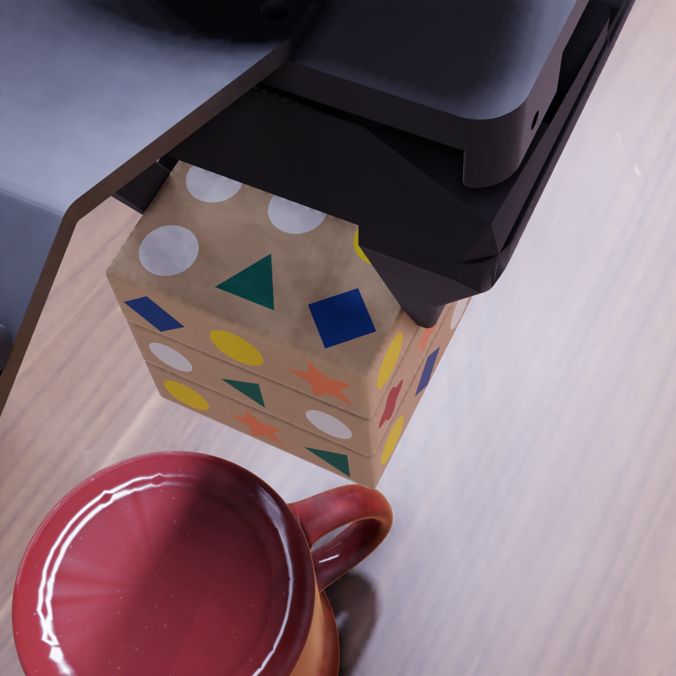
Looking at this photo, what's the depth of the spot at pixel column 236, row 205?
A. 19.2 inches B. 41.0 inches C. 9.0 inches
C. 9.0 inches
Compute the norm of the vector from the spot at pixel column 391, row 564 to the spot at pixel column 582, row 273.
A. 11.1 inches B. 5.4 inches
B. 5.4 inches
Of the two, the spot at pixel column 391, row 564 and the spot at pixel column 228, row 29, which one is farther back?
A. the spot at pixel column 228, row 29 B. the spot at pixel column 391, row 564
B. the spot at pixel column 391, row 564
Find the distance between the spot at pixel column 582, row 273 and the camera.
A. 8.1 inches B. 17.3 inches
B. 17.3 inches
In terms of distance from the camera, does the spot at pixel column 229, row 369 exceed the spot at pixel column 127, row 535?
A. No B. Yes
A. No
